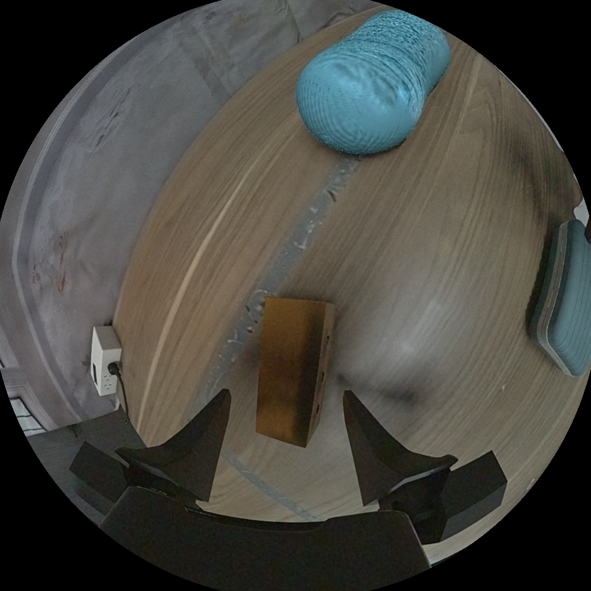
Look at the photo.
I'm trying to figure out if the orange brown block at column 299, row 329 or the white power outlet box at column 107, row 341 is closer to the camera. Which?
The orange brown block.
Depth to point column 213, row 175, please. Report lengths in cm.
21.9 cm.
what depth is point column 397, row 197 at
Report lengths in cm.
14.5 cm.
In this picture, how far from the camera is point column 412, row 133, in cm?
13.8 cm.
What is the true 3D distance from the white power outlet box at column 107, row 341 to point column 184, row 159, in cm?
34.3 cm.
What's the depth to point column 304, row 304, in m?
0.126 m.
